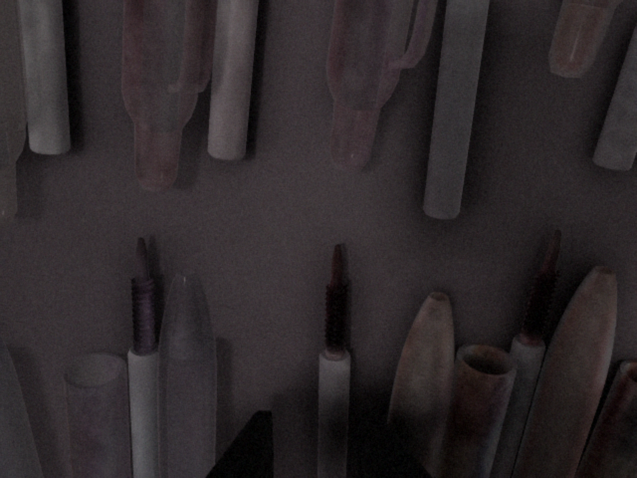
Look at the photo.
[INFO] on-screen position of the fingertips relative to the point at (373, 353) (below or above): Below
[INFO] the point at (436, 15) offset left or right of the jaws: Right by 1.9 cm
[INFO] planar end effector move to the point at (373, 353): Right by 1.1 cm; up by 1.4 cm
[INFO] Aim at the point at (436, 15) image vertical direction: Up
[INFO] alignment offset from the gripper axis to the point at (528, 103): Right by 3.5 cm; up by 6.2 cm
